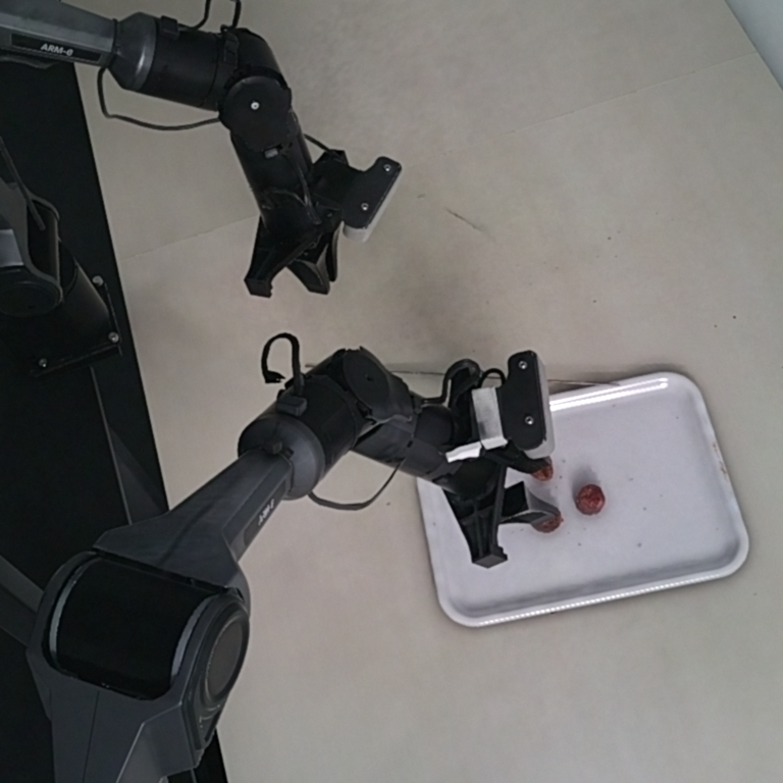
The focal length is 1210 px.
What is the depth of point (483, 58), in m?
1.304
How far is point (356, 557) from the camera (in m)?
1.049
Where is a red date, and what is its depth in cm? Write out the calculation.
Pixel: (583, 502)
Opposite edges: (579, 511), (601, 489)
Apparent size = sqrt((601 - 579)**2 + (511 - 489)**2) = 31 px
Actual size ~ 2.7 cm
Distance from the camera = focal length * actual size / apparent size = 1210 * 2.7 / 31 = 105.4 cm
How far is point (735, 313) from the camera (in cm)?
110.9
